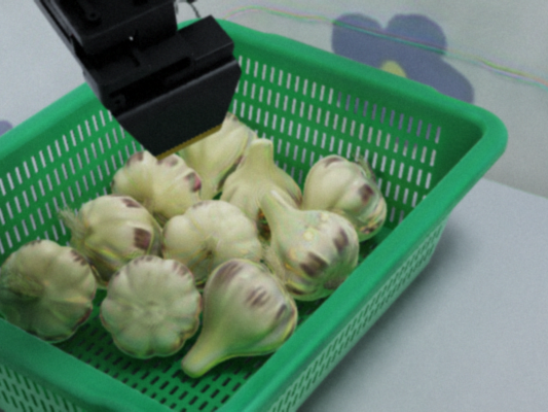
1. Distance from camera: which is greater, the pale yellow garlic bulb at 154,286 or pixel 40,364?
the pale yellow garlic bulb at 154,286
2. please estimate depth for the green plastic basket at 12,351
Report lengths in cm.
I'd say 60.2 centimeters.
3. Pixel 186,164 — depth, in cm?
It's roughly 86.4 centimeters from the lens.
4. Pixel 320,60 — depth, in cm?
I'd say 83.7 centimeters.
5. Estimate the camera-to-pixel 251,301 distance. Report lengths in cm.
It's 70.7 centimeters away.
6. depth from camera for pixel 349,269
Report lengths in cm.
Its depth is about 77.3 centimeters.
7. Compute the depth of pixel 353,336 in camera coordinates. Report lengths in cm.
Looks like 74.9 centimeters.
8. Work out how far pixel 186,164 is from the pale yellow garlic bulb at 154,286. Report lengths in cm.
Somewhere around 16.8 centimeters.
